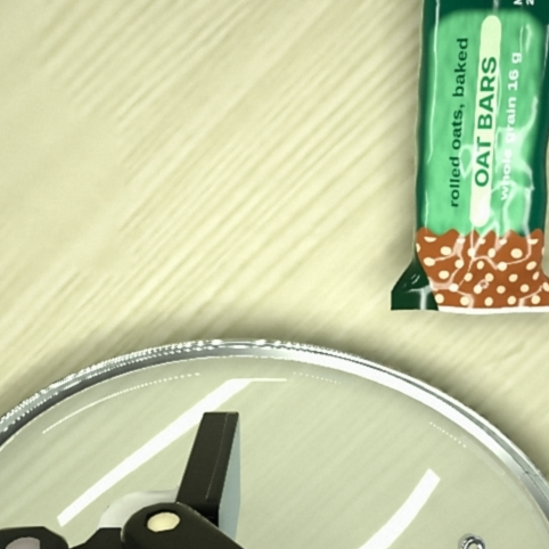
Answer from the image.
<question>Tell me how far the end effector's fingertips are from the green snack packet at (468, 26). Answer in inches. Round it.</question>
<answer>5 inches away.</answer>
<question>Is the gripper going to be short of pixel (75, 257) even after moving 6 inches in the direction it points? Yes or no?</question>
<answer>no</answer>
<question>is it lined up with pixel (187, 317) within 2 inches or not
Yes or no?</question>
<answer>no</answer>
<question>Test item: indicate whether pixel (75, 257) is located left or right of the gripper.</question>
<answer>Easy: left.</answer>
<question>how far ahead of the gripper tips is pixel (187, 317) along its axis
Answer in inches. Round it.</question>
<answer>4 inches from the fingertips.</answer>
